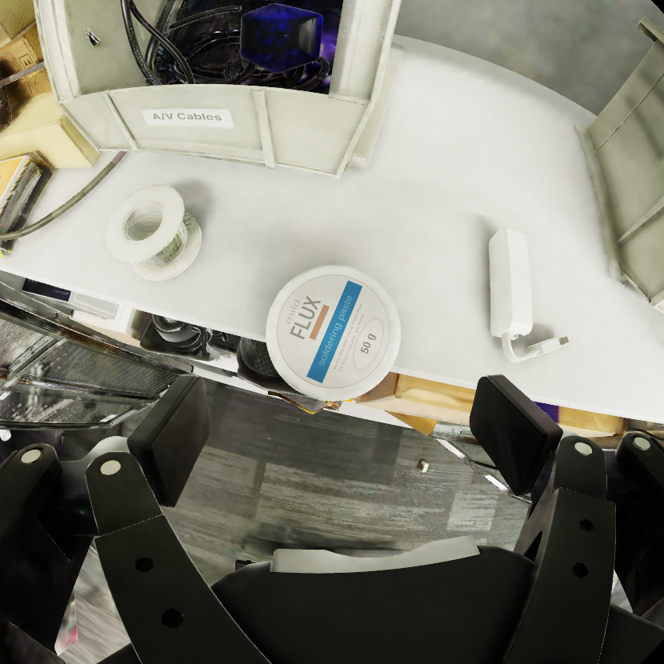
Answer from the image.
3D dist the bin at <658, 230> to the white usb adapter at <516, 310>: 17.6 cm
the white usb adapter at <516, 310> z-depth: 16.2 cm
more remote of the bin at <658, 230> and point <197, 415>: the bin at <658, 230>
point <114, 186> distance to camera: 20.2 cm
